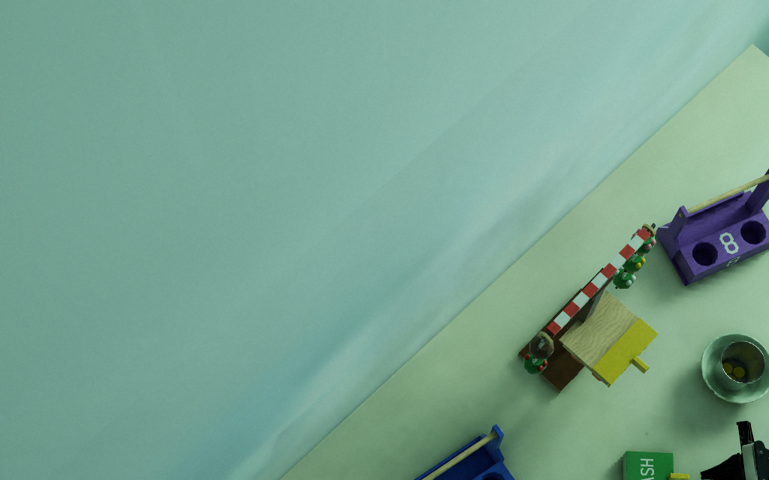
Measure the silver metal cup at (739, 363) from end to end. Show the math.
Real span ~ 9.7 cm
Edges: (715, 376), (762, 352)
Span in pixels = sqrt((762 - 715)**2 + (376 - 352)**2) = 53 px
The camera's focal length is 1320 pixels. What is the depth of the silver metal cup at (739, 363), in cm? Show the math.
Distance from the camera = focal length * real span / span in pixels = 1320 * 9.7 / 53 = 241.6 cm
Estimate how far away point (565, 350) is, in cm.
234.4
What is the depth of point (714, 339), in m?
2.320
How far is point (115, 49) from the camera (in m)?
0.860
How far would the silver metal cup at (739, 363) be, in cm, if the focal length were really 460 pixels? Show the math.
Distance from the camera = focal length * real span / span in pixels = 460 * 9.7 / 53 = 84.2 cm
